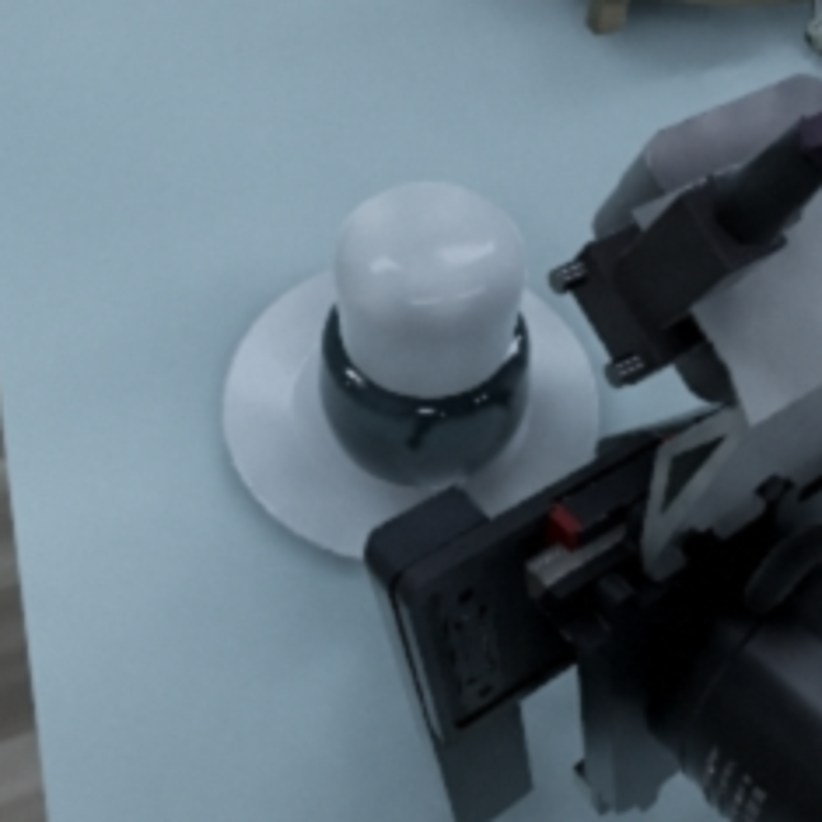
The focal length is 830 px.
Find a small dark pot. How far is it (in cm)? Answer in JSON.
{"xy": [459, 428], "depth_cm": 25.3}
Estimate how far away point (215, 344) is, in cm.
31.9
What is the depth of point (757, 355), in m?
0.116
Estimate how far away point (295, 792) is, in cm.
23.1
